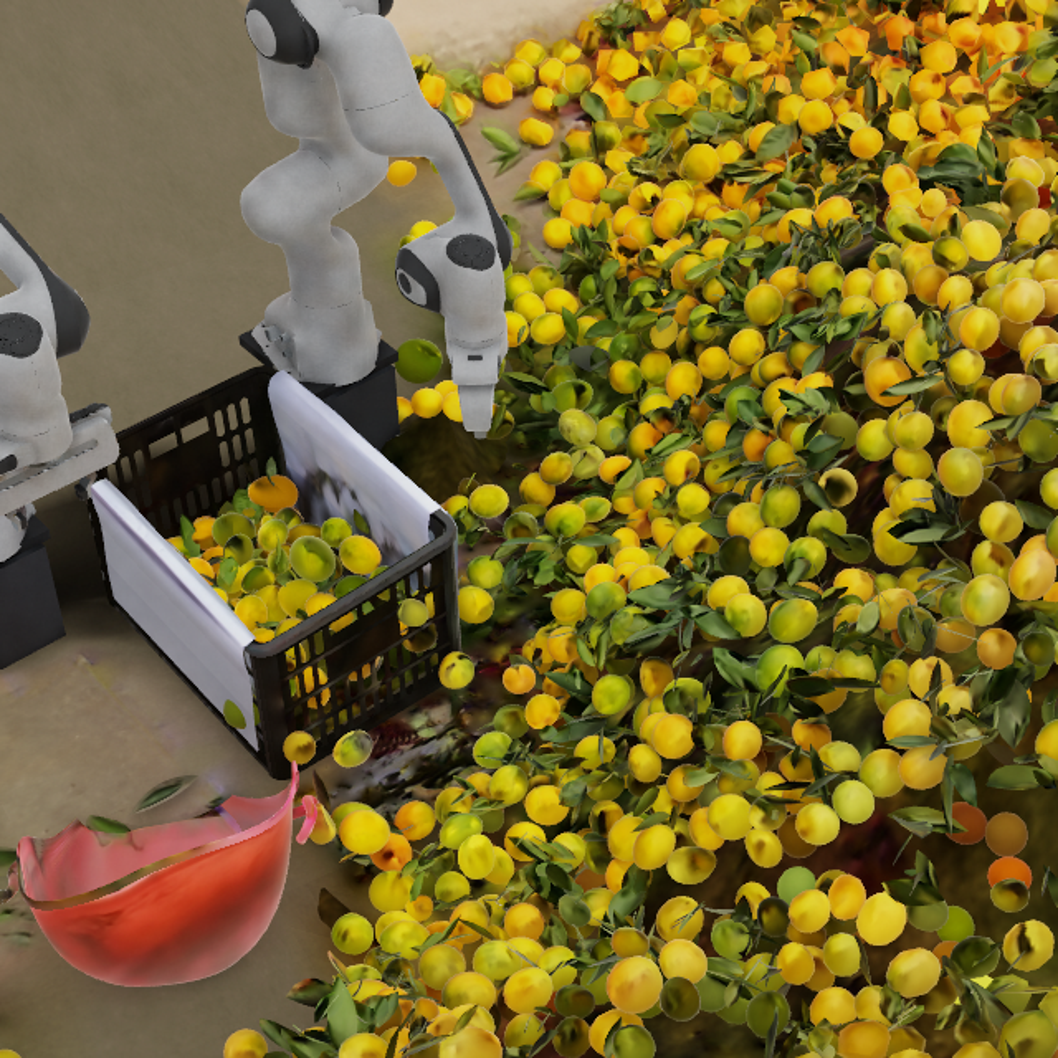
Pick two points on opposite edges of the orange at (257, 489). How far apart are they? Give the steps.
Physical size ≈ 9.0 cm
Endpoints: (233, 501), (285, 476)
Apparent size = sqrt((285 - 233)^2 + (501 - 476)^2) = 58 px
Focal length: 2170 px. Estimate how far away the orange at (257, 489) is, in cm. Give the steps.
Depth = focal length * physical size / apparent size = 2170 * 9.0 / 58 = 336.7 cm
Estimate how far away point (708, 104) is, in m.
4.294
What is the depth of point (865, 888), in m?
2.700
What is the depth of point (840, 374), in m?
3.309
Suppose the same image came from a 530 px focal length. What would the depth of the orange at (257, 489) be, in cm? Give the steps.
Depth = focal length * physical size / apparent size = 530 * 9.0 / 58 = 82.2 cm
